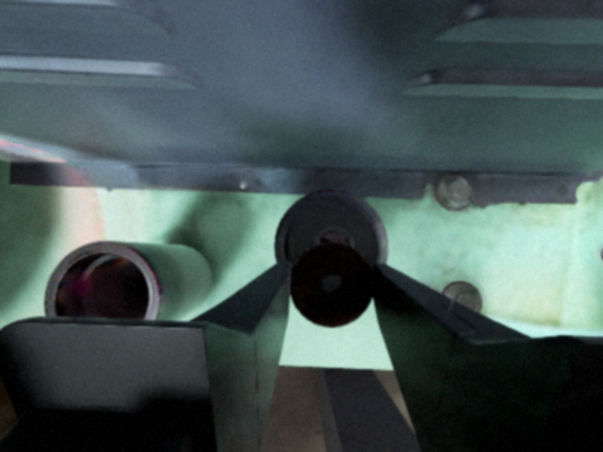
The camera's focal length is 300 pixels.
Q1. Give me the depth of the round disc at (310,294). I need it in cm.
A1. I'd say 11 cm.

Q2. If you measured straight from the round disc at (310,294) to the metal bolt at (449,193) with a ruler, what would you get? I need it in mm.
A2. 164 mm or so.

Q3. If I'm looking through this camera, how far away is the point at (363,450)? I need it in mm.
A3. The point at (363,450) sits about 493 mm away.

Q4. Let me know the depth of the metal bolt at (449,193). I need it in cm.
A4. Around 22 cm.

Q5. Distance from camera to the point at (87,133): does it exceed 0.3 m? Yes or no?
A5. No.

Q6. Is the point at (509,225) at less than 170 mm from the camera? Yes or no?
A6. No.

